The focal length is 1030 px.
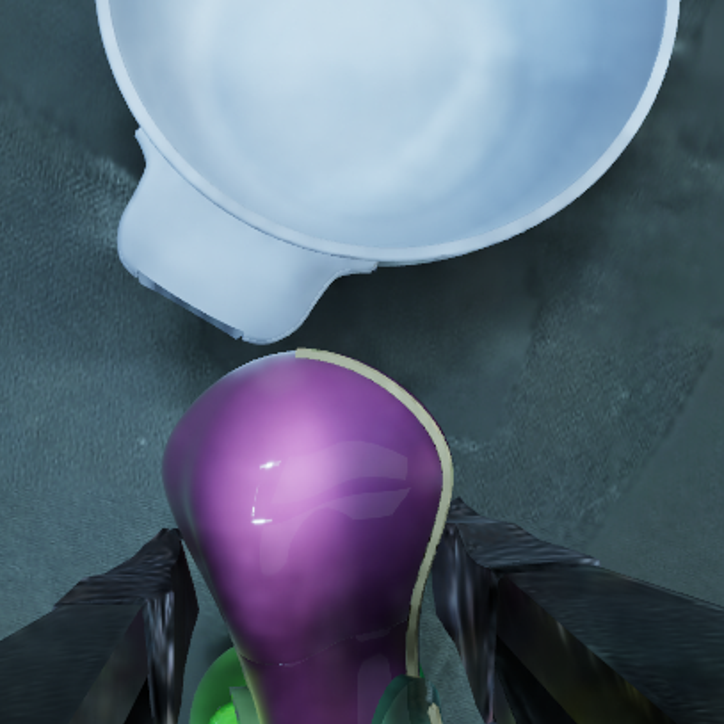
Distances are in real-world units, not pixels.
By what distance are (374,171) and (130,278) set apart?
6.6 cm

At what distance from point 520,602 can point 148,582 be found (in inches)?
1.80

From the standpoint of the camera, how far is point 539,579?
12.0 centimetres

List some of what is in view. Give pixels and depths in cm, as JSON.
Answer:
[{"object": "purple eggplant", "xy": [329, 488], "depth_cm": 12.9}]

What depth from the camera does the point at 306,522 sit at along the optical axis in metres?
0.128

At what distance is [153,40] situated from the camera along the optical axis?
23.0cm

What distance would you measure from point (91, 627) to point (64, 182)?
16.5 centimetres

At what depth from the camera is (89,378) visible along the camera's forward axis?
251mm

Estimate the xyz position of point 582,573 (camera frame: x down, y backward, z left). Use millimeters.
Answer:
(24, -121, -25)

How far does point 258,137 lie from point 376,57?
0.036m

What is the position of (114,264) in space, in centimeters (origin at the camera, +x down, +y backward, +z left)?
(-2.4, -25.4, 6.2)

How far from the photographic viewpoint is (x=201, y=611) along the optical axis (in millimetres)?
250

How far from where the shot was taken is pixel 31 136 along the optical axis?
0.254 metres

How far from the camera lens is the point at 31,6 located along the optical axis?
0.256 metres

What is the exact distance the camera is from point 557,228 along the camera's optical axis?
26.4cm

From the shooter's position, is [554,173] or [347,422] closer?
[347,422]
